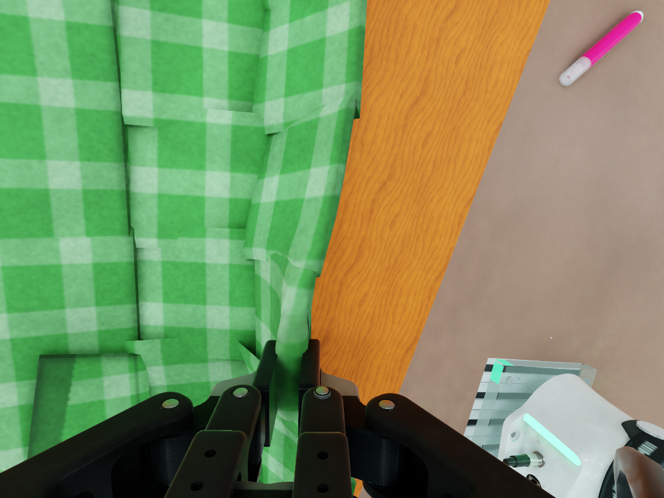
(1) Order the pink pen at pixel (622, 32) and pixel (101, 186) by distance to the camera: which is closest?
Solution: pixel (101, 186)
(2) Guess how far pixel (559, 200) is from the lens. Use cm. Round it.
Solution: 51 cm
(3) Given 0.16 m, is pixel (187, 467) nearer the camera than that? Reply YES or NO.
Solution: YES
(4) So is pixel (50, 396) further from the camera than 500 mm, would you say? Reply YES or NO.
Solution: NO
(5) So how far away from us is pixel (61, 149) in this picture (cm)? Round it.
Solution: 20 cm
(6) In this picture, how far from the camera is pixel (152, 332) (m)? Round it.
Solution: 0.24 m
